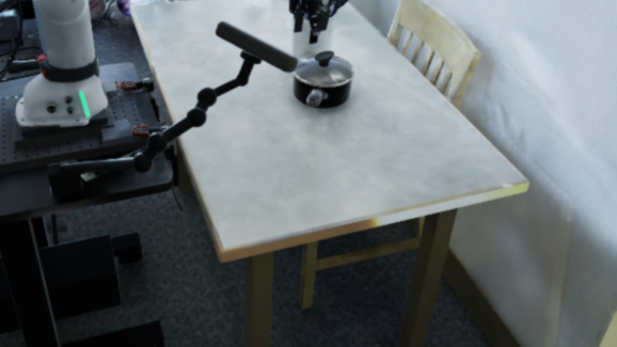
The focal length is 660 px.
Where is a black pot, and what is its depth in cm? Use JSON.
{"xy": [316, 93], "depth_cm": 166.9}
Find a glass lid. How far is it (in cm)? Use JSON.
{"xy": [318, 67], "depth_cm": 179.2}
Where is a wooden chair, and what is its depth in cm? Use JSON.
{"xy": [451, 37], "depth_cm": 192.1}
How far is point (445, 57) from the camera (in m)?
1.94
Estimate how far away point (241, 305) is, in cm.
217.9
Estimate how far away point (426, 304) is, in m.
1.89
